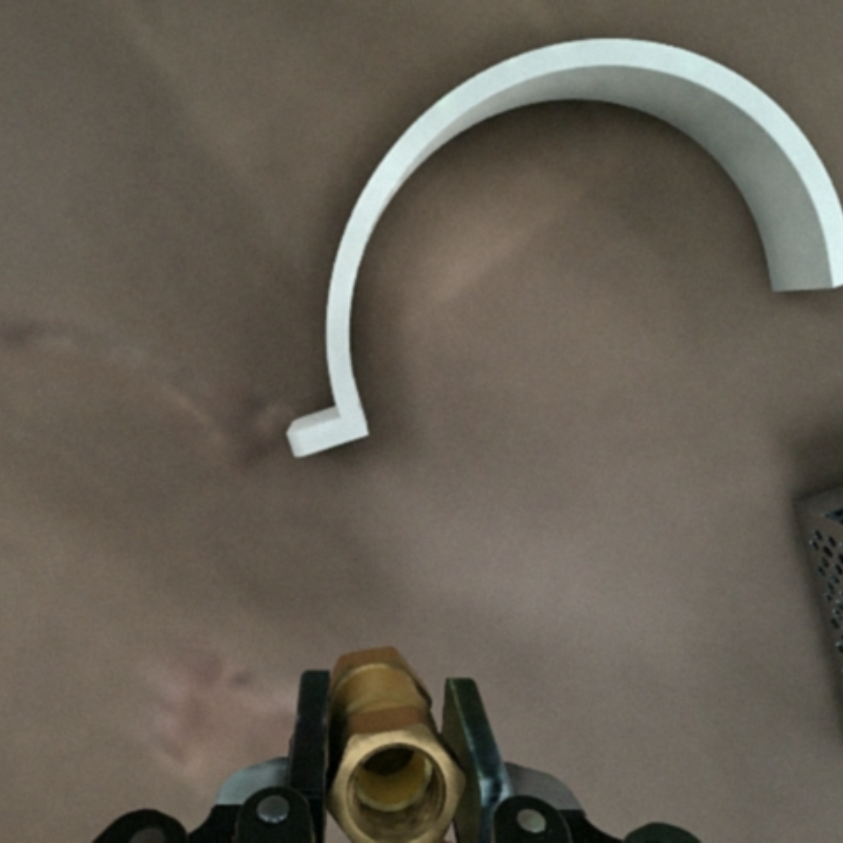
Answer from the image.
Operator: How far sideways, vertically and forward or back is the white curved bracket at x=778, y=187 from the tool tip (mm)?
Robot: right by 124, up by 129 and forward by 67
